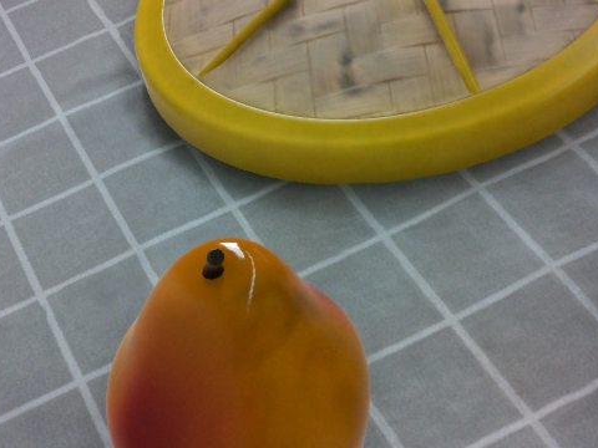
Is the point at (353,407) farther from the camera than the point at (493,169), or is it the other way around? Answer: The point at (493,169).
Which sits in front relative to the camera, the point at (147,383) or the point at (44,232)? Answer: The point at (147,383).
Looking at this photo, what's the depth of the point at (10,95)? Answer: 577 millimetres.
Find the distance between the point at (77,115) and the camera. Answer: 556 millimetres.
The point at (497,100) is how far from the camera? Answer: 482 millimetres.
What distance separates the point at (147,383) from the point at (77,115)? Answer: 223 millimetres.
